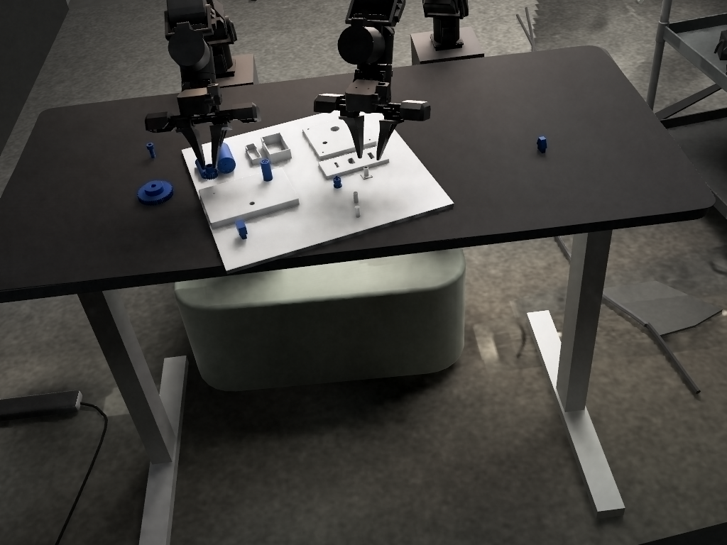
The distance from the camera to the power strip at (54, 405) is 2.13 m.
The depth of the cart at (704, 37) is 2.46 m.
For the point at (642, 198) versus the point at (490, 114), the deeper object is the point at (490, 114).
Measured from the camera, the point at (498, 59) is 1.67 m away.
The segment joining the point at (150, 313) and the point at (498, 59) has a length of 1.33 m.
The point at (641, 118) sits 1.45 m from the camera.
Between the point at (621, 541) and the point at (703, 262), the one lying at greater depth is the point at (703, 262).
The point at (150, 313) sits 2.42 m from the camera.
